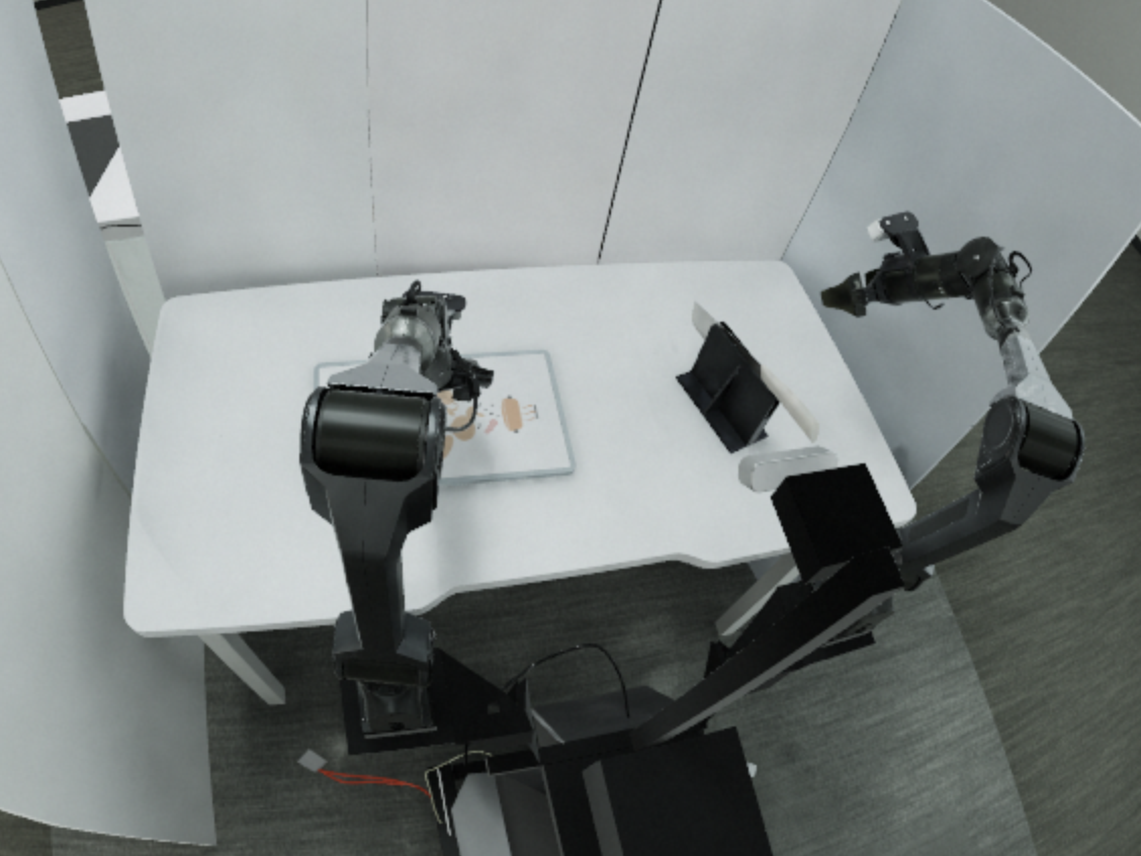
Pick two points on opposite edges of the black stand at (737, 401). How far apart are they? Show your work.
Real size ≈ 17.7 cm
Opposite edges: (700, 348), (765, 439)
Size in the image = √((765 - 700)² + (439 - 348)²) = 112 px
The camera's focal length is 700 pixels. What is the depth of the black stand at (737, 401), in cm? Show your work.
Distance from the camera = focal length · real size / size in the image = 700 · 17.7 / 112 = 110.6 cm
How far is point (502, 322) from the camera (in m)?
1.147
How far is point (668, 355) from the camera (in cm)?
115.3
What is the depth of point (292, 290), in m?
1.133
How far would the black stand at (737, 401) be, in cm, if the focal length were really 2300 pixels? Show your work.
Distance from the camera = focal length · real size / size in the image = 2300 · 17.7 / 112 = 363.5 cm
